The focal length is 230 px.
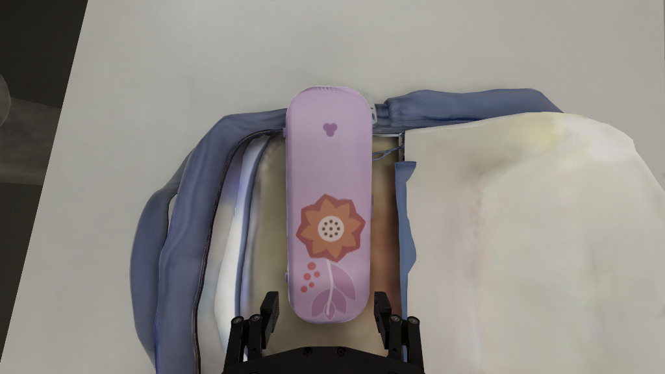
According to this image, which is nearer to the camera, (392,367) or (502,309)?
(392,367)

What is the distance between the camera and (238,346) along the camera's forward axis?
0.12 m

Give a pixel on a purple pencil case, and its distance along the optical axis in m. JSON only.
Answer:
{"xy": [338, 158], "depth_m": 0.205}

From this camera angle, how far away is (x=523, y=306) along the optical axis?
171 mm

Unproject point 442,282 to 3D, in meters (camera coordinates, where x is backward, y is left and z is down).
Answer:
(-0.189, -0.091, 0.080)

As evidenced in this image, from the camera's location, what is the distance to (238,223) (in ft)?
0.82

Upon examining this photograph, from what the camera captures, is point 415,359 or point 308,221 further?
point 308,221

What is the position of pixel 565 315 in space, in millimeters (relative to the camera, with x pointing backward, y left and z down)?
(-163, -167, 92)

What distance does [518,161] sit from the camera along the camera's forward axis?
183 millimetres

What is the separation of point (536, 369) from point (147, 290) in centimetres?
29.4

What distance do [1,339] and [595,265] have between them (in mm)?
1857

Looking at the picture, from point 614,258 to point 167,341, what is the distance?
32.8cm

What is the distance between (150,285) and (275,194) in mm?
135

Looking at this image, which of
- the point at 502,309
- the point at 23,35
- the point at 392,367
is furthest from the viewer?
the point at 23,35

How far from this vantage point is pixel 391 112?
24.9 cm

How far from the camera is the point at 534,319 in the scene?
16.8 cm

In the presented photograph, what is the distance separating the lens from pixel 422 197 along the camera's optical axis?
0.21 m

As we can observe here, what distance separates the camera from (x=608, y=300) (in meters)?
0.16
